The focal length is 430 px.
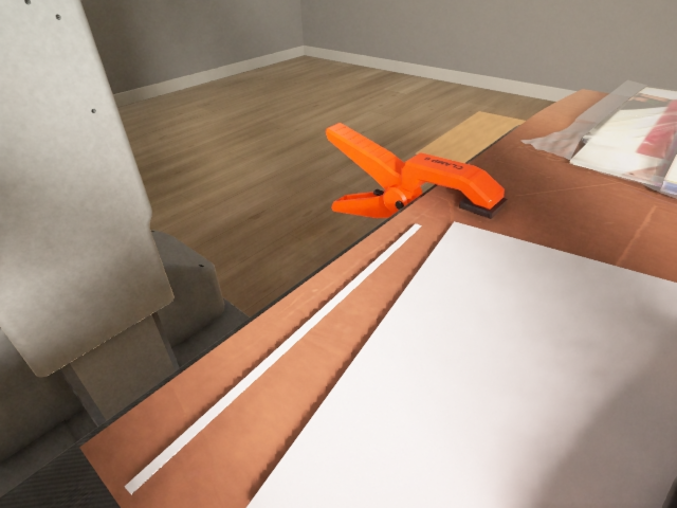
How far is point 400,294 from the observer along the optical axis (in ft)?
0.749

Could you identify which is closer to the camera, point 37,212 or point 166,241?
point 37,212

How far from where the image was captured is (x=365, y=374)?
184 millimetres

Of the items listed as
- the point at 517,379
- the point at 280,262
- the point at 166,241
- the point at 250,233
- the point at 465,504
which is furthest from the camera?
the point at 250,233

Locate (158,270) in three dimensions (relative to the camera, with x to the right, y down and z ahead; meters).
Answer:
(-0.216, 0.020, 0.511)

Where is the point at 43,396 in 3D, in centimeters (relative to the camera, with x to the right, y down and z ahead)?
(-44.4, 21.5, 64.3)

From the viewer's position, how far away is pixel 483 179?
28.8 cm

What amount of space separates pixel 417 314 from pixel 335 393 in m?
0.060

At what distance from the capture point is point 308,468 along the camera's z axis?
15.3 cm

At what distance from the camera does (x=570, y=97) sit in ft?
1.625

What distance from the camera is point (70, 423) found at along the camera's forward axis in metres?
0.684

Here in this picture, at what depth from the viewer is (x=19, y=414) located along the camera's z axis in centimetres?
62.6

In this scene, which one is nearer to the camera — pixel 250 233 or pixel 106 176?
pixel 106 176

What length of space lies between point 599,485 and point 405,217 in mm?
182

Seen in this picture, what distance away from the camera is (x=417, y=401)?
0.568 feet

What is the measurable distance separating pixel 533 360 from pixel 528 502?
6.2 cm

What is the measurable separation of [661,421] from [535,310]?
2.58 inches
